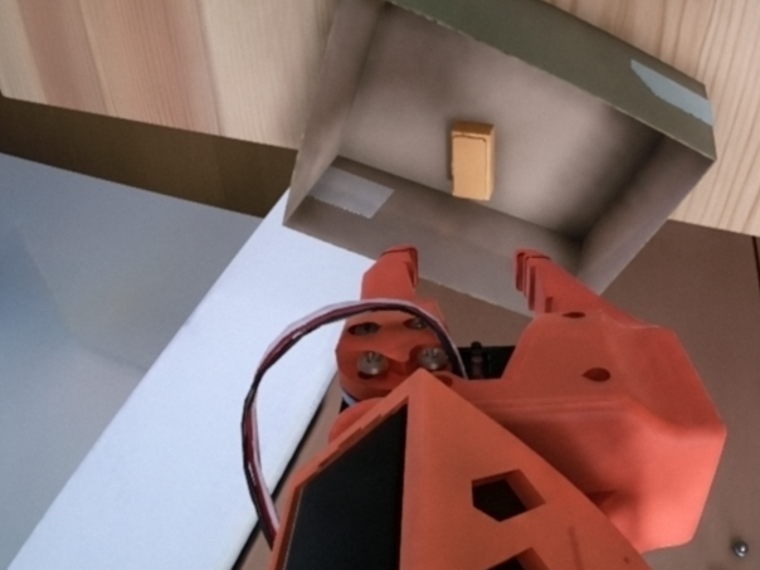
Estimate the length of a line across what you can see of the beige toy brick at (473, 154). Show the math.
Real size ≈ 3.3 cm
Endpoints: (473, 122), (473, 198)
Size in pixels = 198 - 122 = 76 px
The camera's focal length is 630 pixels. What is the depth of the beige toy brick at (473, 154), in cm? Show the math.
Distance = focal length · real size / size in pixels = 630 · 3.3 / 76 = 27.4 cm
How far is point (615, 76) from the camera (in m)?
0.197
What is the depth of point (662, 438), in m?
0.092
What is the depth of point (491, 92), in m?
0.251
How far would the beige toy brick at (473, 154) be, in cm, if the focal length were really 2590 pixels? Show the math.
Distance = focal length · real size / size in pixels = 2590 · 3.3 / 76 = 112.5 cm
